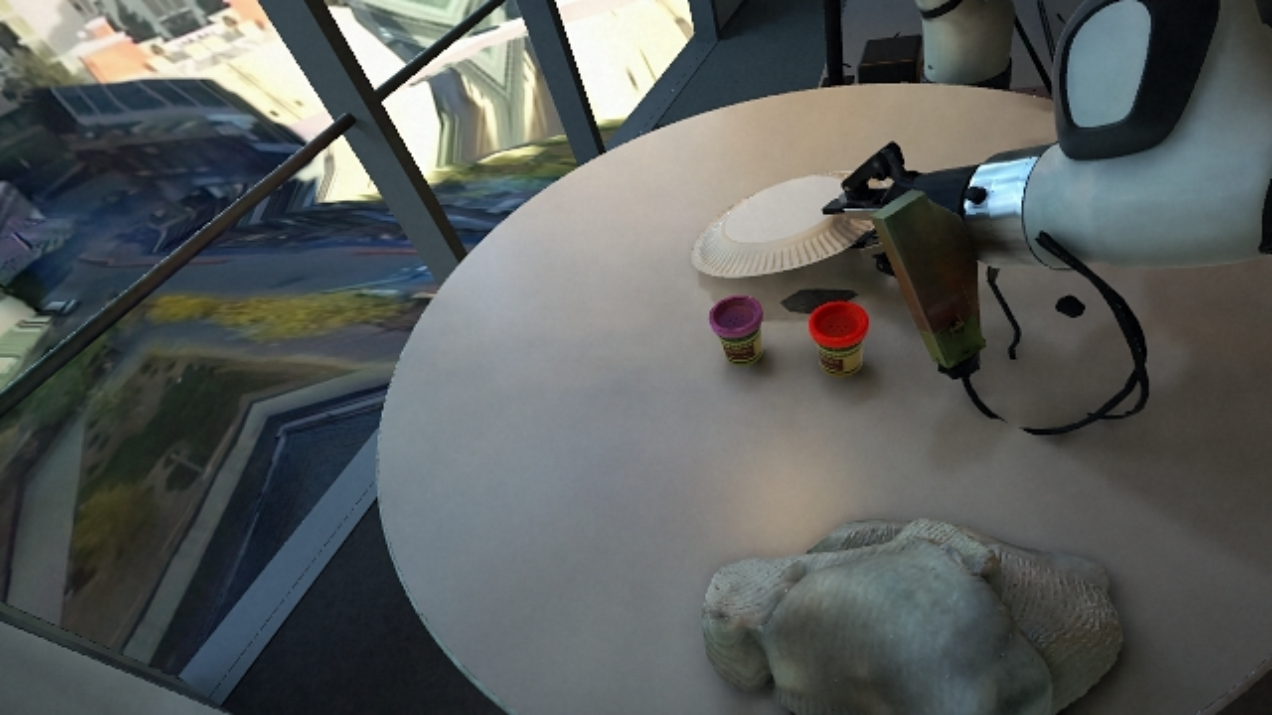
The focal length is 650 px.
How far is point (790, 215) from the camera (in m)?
0.702
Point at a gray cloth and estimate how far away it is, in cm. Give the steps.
Location: (911, 616)
Opposite edges: (702, 616), (1118, 616)
Size in the image = 1118 − 702 = 416 px
Real size ≈ 25.7 cm
Depth = focal length × real size / size in the image = 650 × 25.7 / 416 = 40.2 cm
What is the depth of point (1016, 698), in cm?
35.5
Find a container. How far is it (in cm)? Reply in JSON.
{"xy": [736, 356], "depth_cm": 63.1}
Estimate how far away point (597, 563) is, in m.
0.539
